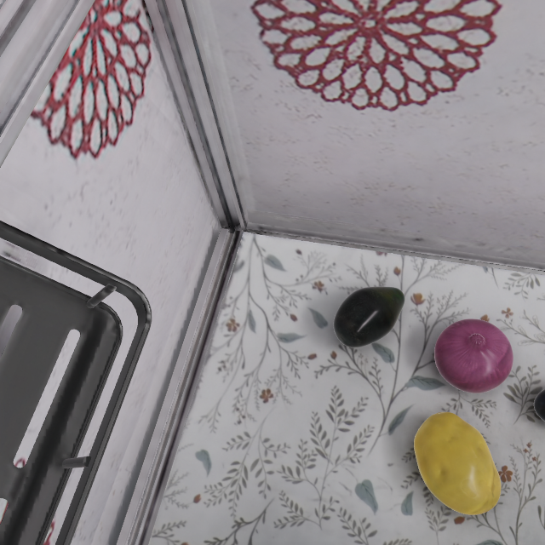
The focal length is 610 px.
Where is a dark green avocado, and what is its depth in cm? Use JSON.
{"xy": [361, 321], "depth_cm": 62.9}
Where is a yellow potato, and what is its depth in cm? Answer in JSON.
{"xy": [473, 487], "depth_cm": 54.4}
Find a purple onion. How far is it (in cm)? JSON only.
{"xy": [479, 343], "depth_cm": 59.1}
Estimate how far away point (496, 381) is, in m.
0.598
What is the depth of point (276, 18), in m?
0.547
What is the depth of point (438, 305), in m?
0.687
